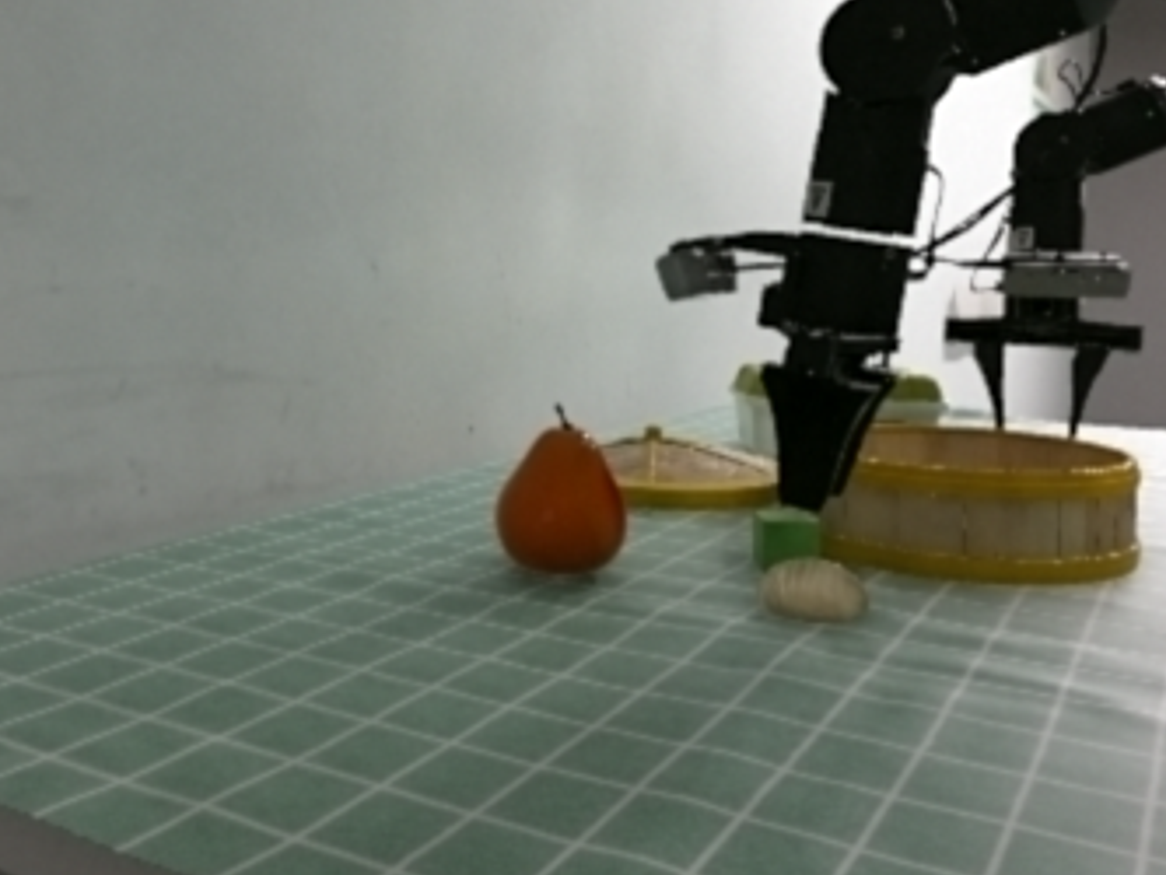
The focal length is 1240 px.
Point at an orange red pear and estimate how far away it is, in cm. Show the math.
Location: (551, 491)
Endpoints: (527, 570), (601, 458)
Apparent size = √((601 - 527)² + (570 - 458)²) = 134 px
Physical size ≈ 7.9 cm
Depth = focal length × physical size / apparent size = 1240 × 7.9 / 134 = 73.1 cm
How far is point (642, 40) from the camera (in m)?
1.425
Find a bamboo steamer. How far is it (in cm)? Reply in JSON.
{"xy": [982, 530], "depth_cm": 72.9}
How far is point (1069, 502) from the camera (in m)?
0.729
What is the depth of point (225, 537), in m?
0.819
